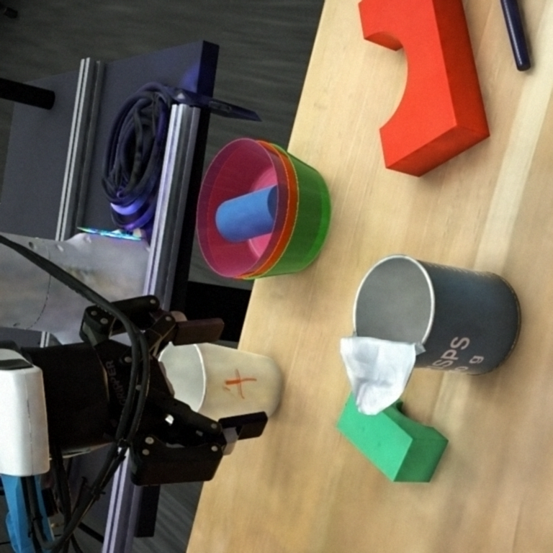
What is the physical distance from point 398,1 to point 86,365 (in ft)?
1.207

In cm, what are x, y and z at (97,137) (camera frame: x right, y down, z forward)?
(-25.1, -19.4, 144.3)

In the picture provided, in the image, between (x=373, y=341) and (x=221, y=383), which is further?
(x=221, y=383)

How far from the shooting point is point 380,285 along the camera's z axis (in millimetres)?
718

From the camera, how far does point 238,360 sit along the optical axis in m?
0.884

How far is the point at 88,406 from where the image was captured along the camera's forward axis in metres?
0.668

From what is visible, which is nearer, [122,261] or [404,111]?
[404,111]

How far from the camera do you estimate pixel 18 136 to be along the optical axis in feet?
5.459

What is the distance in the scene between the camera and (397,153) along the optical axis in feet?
2.539

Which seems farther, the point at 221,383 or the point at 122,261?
the point at 122,261

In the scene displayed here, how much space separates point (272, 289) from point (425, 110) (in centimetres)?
25.2

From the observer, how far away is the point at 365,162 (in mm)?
857

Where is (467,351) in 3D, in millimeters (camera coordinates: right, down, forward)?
(127, 50, 685)

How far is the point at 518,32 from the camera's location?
0.729m

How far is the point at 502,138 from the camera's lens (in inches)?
29.16

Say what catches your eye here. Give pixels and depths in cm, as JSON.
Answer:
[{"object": "green block", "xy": [392, 446], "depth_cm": 73.6}, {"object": "orange bowl", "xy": [291, 214], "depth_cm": 83.9}, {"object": "dark blue pen", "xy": [513, 21], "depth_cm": 73.3}, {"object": "green bowl", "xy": [304, 240], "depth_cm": 85.9}, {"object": "red arch block", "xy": [422, 132], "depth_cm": 75.5}, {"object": "grey can", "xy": [475, 341], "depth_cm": 68.3}]

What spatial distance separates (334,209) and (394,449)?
236 mm

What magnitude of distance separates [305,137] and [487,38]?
0.702 feet
